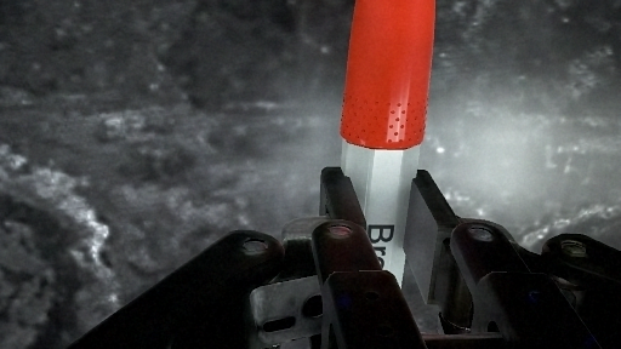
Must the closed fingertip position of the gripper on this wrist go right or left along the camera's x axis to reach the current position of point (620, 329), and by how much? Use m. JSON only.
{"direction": "right", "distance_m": 0.046}

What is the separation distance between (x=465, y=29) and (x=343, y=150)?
64 millimetres

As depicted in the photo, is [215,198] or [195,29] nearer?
[195,29]

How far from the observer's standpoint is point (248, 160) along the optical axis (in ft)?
0.659

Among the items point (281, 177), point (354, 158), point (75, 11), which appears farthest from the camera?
point (281, 177)

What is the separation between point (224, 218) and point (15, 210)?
0.229 ft

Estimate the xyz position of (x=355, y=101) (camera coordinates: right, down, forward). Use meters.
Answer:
(0.011, -0.018, 0.149)

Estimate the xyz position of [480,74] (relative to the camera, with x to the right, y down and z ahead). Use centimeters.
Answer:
(5.6, -3.3, 19.6)

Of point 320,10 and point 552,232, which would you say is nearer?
point 320,10

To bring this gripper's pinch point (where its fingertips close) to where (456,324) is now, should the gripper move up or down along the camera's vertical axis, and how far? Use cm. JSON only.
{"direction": "down", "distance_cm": 2.6}

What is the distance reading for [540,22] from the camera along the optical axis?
191 millimetres

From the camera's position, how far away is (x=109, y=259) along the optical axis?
211 mm

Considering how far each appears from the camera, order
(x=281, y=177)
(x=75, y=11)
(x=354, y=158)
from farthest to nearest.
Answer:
(x=281, y=177) > (x=75, y=11) > (x=354, y=158)

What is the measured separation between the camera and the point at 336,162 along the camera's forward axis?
20.4cm

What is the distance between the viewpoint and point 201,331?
0.101m

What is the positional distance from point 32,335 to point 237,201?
9.3 cm

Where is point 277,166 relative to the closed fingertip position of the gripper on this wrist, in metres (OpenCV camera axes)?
(-0.029, -0.010, 0.030)

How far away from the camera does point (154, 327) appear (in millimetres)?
93

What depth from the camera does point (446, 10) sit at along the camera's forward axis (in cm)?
18.7

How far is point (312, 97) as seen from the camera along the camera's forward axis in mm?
194

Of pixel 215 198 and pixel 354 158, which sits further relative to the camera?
pixel 215 198

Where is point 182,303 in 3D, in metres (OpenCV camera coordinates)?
(-0.021, 0.022, 0.100)

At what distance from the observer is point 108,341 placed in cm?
9.0

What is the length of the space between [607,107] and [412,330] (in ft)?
0.499

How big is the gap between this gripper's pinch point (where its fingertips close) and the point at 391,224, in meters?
0.013
